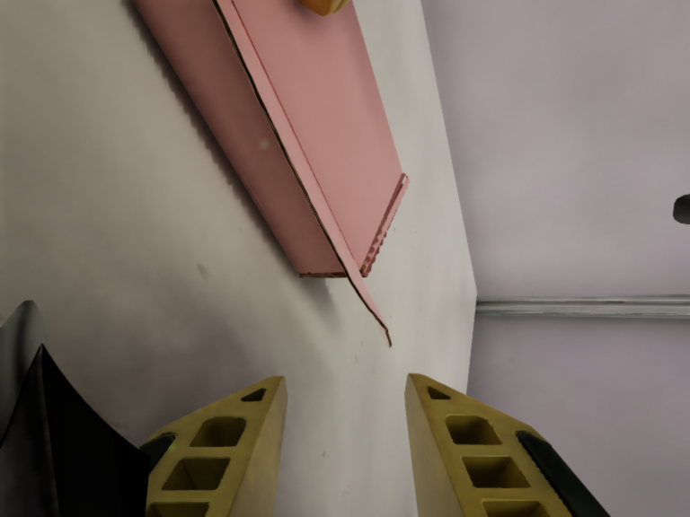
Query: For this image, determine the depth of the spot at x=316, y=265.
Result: 17.6 cm
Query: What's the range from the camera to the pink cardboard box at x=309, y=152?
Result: 13.3 cm
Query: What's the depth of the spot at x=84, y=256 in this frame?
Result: 10.0 cm
